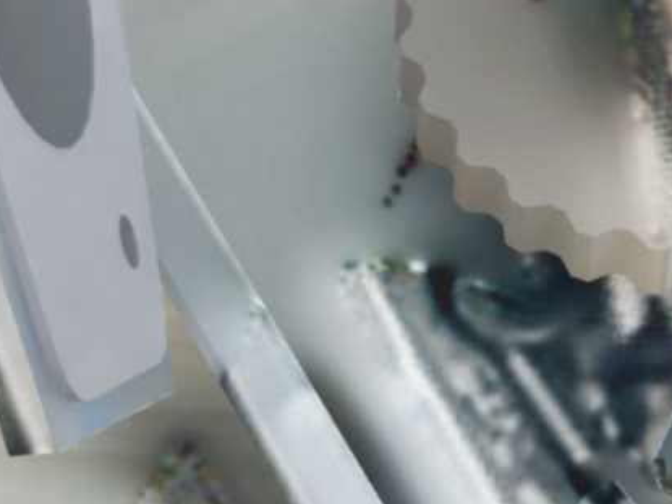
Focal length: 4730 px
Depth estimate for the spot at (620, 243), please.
~69.4 cm.

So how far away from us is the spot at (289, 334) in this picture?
~69.5 cm.

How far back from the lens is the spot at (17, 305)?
~55.3 cm.

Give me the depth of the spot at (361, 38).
~72.3 cm.

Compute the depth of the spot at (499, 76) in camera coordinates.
~70.4 cm.

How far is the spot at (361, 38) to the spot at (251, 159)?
~2.7 cm.

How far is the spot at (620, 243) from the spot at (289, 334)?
~5.0 cm.

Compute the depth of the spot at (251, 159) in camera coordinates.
~71.1 cm.

